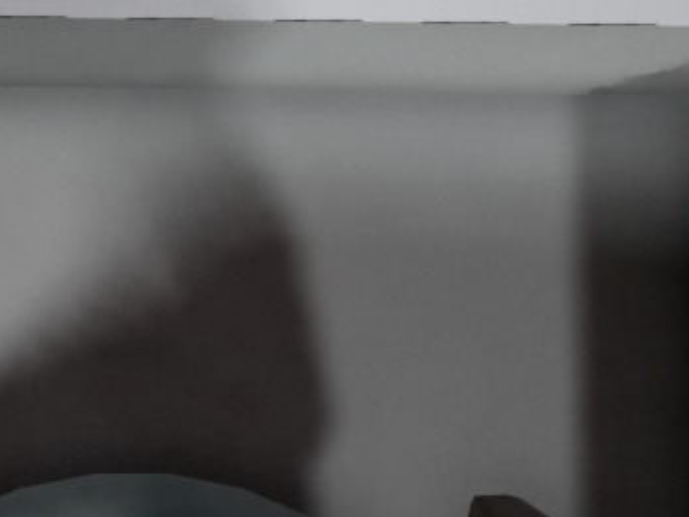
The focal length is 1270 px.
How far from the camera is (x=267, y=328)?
10.3cm

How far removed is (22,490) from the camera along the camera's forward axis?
3.13 inches

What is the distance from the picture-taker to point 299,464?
0.334 feet

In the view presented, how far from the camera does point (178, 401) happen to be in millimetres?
102

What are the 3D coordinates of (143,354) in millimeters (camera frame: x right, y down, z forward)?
(-16, 8, 102)

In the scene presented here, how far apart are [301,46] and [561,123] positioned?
0.027 m

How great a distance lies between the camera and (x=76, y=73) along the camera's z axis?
9.8 cm

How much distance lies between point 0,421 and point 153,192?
0.87 inches

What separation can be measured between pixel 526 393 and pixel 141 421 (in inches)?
1.22

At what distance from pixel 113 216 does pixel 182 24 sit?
0.024 metres

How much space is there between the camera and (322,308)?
0.103 m

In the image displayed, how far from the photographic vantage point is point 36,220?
0.334ft

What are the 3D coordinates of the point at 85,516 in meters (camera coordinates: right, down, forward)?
(-0.015, 0.015, 0.075)

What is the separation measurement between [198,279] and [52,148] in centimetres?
1.6

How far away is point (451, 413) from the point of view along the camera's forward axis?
4.06 inches

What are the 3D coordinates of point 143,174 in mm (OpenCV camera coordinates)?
(-16, -7, 103)

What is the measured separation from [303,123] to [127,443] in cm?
3.0

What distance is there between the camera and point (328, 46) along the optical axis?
89 mm
